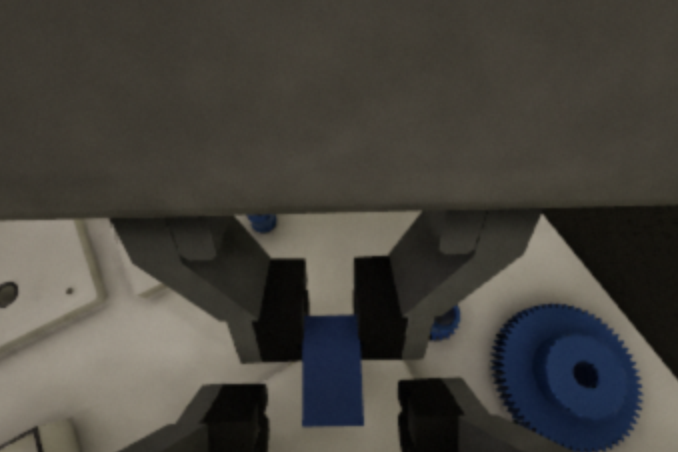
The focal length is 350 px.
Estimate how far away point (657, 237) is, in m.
0.195
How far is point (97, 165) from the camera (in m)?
0.035
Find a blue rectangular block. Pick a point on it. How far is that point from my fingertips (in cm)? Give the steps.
Where the fingertips would meet: at (333, 406), depth ≈ 8.5 cm
Blue rectangular block: at (335, 345), depth ≈ 7.2 cm
Forward = object depth − fingertip depth = 7.2 − 8.5 = -1.3 cm
Right of the fingertips ≈ 0.0 cm
Down from the fingertips ≈ -1.9 cm
Distance = √(forward² + right² + down²) = √((-1.3)² + 0.0² + (-1.9)²) = 2.3 cm
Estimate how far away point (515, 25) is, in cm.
2.8
